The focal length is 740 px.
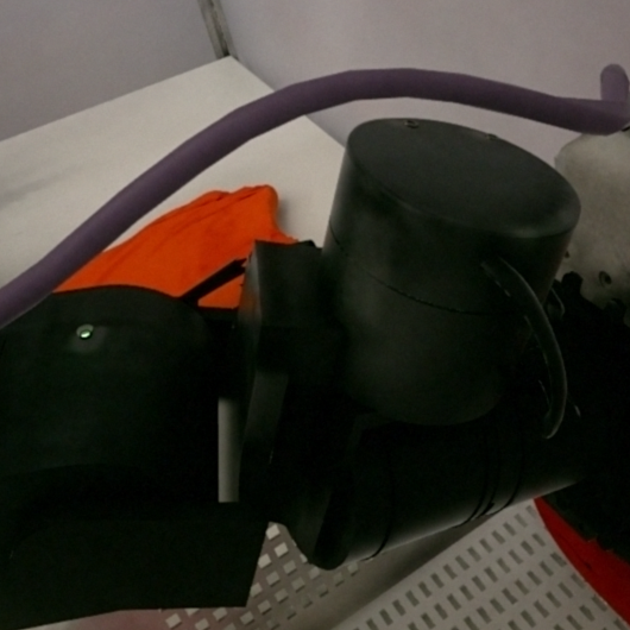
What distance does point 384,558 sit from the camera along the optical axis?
437 mm

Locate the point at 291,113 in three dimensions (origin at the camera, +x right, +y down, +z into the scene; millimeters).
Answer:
(-4, -38, 137)

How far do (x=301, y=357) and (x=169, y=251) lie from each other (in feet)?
1.894

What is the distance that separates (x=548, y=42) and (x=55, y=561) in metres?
0.408

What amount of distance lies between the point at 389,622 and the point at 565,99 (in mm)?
350

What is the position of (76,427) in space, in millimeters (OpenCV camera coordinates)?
(-54, 25, 174)

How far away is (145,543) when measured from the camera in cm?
17.5

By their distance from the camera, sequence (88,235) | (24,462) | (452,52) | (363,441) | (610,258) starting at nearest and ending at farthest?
(88,235) < (24,462) < (363,441) < (610,258) < (452,52)

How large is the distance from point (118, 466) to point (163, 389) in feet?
0.091

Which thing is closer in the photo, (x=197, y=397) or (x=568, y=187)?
(x=568, y=187)

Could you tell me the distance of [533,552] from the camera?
1.431ft

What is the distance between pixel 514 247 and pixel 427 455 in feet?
0.238

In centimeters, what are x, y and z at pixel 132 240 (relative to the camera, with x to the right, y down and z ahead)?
(-18.5, -7.6, 76.3)

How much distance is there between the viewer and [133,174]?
3.090 ft

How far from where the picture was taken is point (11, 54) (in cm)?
112.8

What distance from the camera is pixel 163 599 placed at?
190 mm

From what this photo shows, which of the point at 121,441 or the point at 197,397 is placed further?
the point at 197,397

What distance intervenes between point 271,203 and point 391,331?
1.996ft

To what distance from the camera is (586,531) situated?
26.8 centimetres

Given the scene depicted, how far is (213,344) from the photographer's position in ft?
0.750

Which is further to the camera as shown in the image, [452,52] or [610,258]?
[452,52]

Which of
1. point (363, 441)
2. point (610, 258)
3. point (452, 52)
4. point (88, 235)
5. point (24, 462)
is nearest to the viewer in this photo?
point (88, 235)

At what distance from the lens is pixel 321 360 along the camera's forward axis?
6.91 inches
